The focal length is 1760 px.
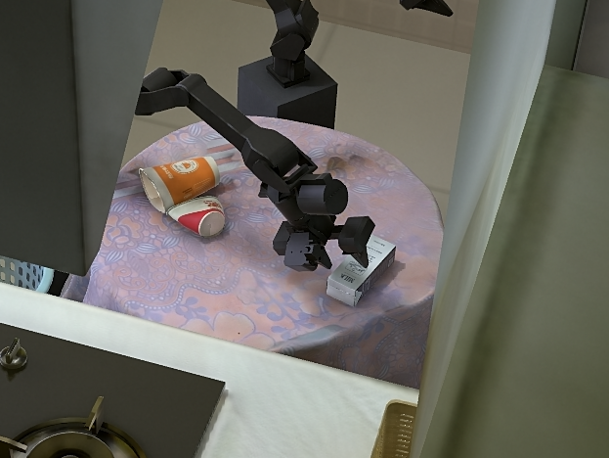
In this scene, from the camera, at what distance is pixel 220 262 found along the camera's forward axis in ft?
9.89

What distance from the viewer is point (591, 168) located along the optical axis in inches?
89.86

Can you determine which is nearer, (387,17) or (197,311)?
(197,311)

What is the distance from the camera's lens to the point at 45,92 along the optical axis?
1.58 m

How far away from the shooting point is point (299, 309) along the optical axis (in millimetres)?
2939

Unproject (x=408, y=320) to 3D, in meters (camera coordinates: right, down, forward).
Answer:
(0.176, 0.155, 2.984)

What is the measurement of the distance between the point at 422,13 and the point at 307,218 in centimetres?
188.7

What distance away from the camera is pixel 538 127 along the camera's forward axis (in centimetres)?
233.4

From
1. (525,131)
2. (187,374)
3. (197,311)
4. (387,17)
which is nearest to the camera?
(525,131)

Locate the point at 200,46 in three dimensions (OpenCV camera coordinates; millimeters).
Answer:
(-273, -481, 4638)

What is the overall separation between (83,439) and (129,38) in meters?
0.96

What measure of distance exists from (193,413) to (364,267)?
463 mm

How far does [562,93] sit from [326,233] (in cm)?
61.1

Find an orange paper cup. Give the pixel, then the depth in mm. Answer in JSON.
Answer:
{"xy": [165, 195], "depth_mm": 3078}

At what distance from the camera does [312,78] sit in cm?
341.6

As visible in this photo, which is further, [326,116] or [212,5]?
[212,5]

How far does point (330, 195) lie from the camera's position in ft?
9.10

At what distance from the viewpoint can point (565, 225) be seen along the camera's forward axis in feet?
7.24
